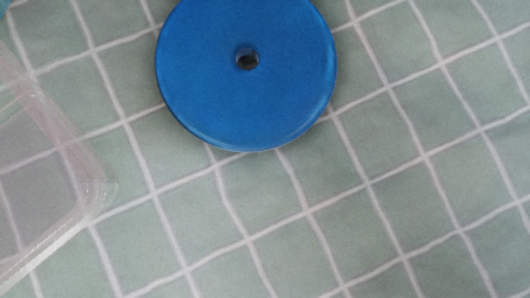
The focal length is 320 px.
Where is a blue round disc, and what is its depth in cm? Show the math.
Pixel: (277, 83)
Edge pixels: (155, 76), (336, 76)
Span in the image = 336 - 155 = 181 px
Physical span ≈ 10.5 cm
Distance = focal length × physical span / span in the image = 320 × 10.5 / 181 = 18.6 cm
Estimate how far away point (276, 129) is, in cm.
18.3
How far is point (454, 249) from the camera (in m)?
0.190
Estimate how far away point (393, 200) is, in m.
0.192
